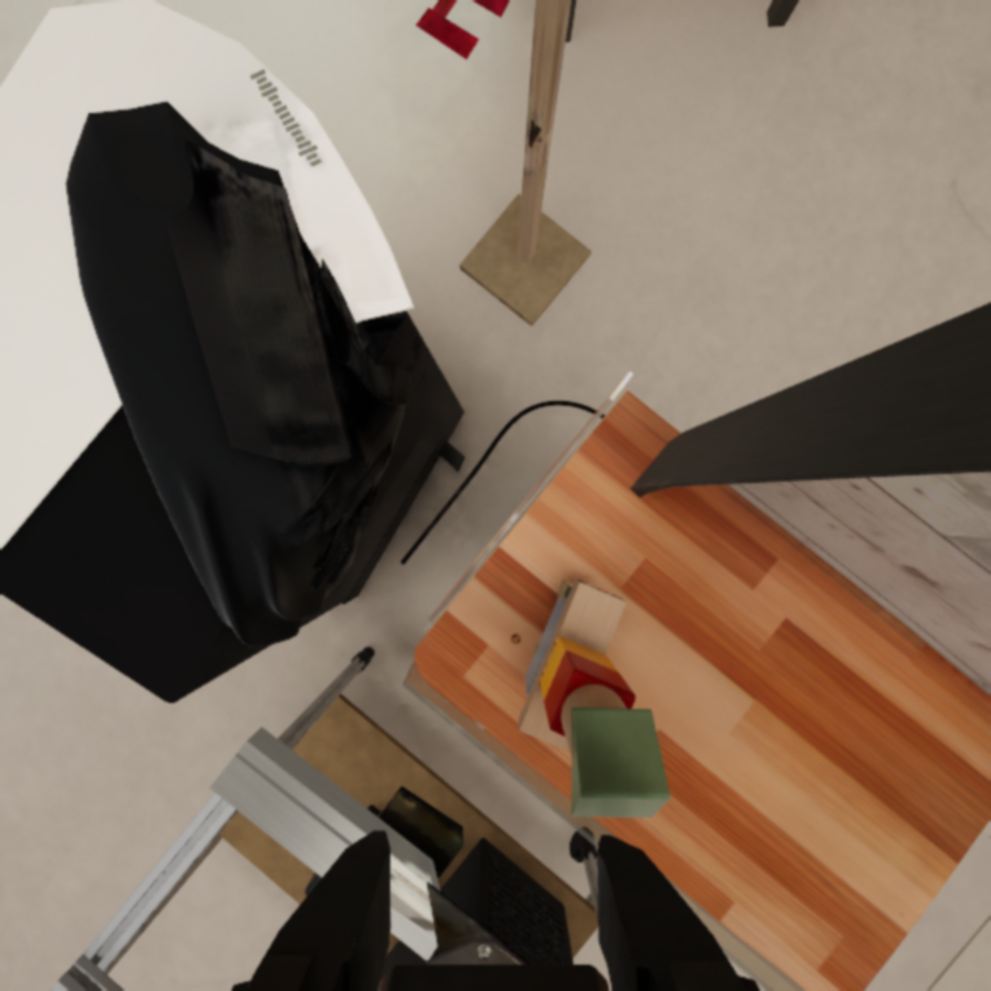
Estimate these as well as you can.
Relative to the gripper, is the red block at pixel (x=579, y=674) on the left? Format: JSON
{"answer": false}
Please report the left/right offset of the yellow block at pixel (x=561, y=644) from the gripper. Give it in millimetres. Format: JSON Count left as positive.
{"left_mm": -35}
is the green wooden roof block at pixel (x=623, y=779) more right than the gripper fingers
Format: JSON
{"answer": true}
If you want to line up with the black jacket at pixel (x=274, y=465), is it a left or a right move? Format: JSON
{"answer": "left"}
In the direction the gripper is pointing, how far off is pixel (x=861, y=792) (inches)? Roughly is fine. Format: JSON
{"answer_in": 8}
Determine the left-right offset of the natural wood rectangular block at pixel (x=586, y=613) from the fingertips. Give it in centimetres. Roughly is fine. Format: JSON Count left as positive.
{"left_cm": -5}
